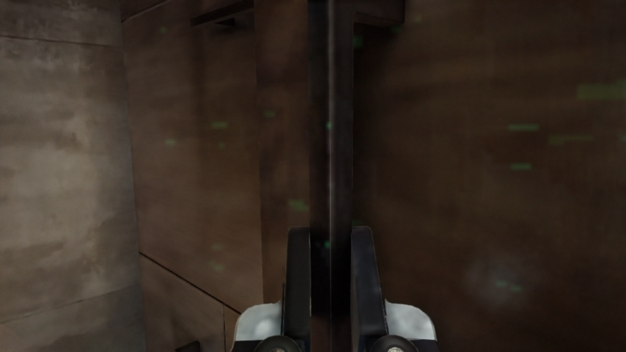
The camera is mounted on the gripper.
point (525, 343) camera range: 12 cm
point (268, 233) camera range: 20 cm
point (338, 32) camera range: 12 cm
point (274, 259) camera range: 20 cm
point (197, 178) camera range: 56 cm
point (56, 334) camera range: 76 cm
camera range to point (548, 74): 11 cm
